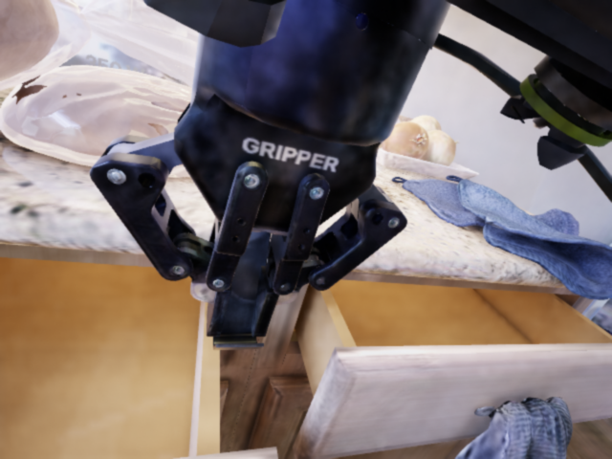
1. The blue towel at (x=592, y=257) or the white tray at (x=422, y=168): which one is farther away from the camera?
The white tray.
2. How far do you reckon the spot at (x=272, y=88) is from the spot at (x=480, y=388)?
330 millimeters.
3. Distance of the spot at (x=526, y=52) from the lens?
917 millimeters.
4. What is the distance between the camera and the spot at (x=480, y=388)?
289 millimeters.
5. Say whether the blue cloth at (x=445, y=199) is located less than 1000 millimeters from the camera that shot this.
Yes.
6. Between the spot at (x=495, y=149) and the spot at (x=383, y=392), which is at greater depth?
The spot at (x=495, y=149).
